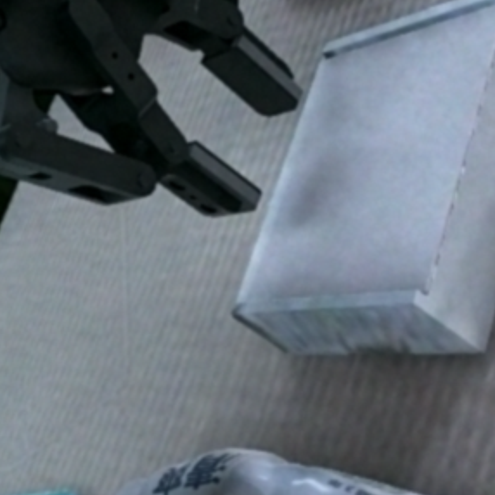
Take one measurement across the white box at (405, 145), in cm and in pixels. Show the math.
Actual span ~ 13.9 cm
Opposite edges: (352, 352), (442, 3)
Span in the image = sqrt((442 - 352)**2 + (352 - 3)**2) = 360 px
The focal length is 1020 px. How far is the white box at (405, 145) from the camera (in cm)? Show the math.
Depth = focal length * actual span / span in the image = 1020 * 13.9 / 360 = 39.4 cm
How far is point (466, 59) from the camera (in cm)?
37.2
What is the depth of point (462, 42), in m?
0.378
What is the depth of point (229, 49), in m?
0.381
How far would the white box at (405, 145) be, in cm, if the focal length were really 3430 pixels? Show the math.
Depth = focal length * actual span / span in the image = 3430 * 13.9 / 360 = 132.4 cm
